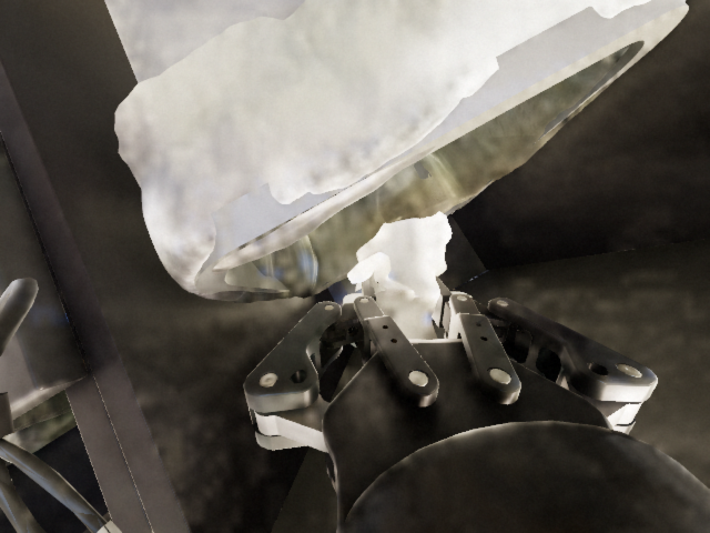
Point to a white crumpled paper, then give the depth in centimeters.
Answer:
[397,252], 15.3 centimeters

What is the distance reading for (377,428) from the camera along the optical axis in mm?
66

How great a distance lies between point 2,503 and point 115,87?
361 mm

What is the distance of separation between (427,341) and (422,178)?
473 mm

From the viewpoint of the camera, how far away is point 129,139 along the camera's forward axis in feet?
0.509

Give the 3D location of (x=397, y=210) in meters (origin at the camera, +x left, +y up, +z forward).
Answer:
(-0.087, 0.114, 0.489)

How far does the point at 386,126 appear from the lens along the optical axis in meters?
0.130

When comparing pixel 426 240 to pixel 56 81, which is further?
pixel 56 81

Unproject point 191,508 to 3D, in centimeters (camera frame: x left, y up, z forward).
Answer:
(8.7, -12.8, 12.7)

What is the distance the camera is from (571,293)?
265 millimetres

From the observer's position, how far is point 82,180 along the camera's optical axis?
0.170m

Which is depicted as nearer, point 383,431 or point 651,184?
point 383,431

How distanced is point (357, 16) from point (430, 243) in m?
0.143

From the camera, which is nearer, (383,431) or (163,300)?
(383,431)

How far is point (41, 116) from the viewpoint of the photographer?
167mm

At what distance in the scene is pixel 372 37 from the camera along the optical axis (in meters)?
0.140

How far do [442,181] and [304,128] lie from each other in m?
0.399

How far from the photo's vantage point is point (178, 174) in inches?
5.58
